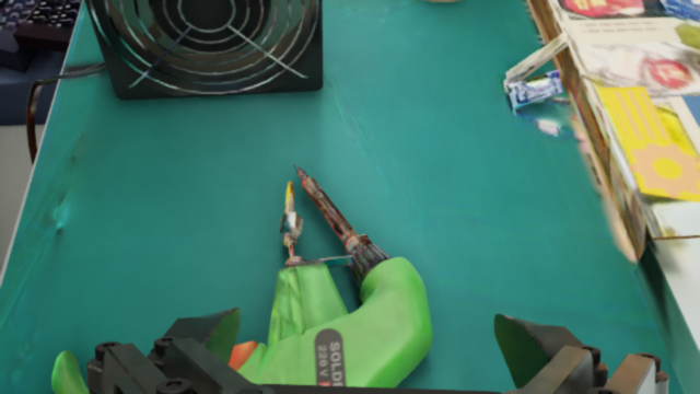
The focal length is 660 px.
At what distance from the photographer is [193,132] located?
0.369 meters

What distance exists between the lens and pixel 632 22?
1.325ft

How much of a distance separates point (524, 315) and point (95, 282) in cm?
19.9

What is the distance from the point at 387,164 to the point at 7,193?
79.8 centimetres

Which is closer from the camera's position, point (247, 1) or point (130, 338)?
point (130, 338)

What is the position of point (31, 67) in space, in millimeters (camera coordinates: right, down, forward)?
(-525, -213, 1083)

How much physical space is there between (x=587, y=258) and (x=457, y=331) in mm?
79

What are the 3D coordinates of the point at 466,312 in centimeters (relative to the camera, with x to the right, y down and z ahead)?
(5.4, 5.3, 30.2)

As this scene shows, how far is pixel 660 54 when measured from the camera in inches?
15.16

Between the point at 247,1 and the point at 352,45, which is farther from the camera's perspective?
the point at 352,45

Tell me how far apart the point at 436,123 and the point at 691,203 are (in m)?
0.138

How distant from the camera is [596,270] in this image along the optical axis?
0.319m

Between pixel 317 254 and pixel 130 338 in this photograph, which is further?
pixel 317 254

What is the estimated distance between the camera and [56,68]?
1.083 m

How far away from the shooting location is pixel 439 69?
0.408 m

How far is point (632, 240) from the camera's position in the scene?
32.8 centimetres

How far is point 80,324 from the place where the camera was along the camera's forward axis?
29.3cm

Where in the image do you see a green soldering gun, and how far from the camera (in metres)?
(394, 342), 0.262 metres
